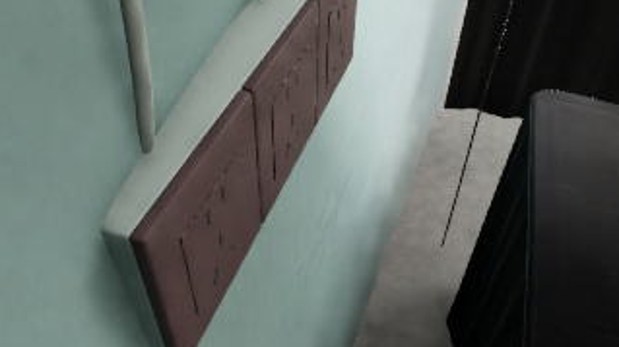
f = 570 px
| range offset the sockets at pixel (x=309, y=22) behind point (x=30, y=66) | 14.8 cm. |
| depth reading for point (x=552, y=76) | 218.4 cm. |
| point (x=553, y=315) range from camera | 79.4 cm. |
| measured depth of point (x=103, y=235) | 18.6 cm. |
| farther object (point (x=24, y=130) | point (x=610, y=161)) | Point (x=610, y=161). |
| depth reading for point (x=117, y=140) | 18.9 cm. |
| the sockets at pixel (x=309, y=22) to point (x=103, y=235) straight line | 15.6 cm. |
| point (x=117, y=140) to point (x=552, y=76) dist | 226.7 cm. |
